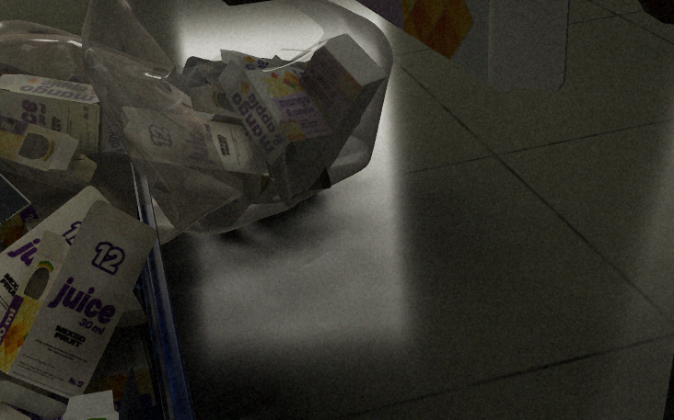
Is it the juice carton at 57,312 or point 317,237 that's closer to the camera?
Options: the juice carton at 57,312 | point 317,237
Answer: the juice carton at 57,312
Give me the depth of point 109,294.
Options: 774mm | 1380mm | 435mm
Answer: 774mm
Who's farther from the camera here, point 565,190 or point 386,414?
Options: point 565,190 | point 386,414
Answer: point 565,190
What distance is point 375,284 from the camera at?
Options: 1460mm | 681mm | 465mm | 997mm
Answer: 997mm
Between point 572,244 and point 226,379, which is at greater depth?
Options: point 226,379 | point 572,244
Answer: point 572,244
